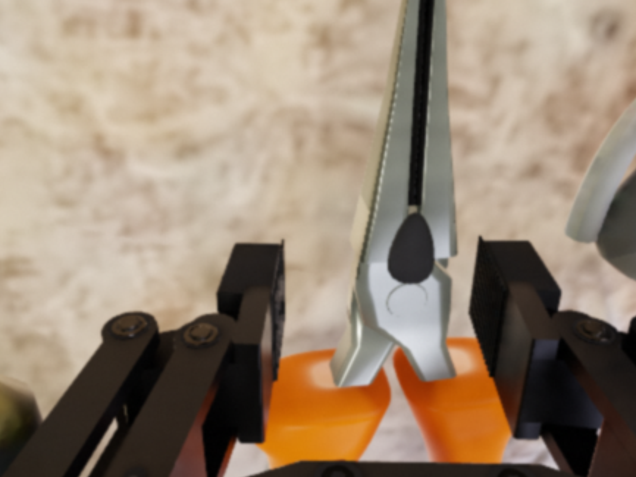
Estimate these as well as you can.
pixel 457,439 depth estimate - 12 centimetres
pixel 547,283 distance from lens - 9 centimetres
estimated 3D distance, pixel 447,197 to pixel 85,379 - 6 centimetres
